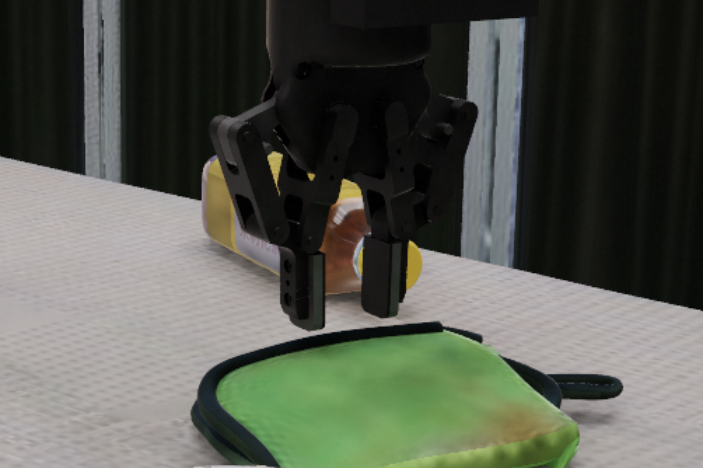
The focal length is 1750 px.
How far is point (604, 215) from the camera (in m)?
1.417
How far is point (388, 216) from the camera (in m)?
0.821
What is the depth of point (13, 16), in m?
1.797
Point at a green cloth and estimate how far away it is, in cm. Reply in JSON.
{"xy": [451, 414], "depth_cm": 76.6}
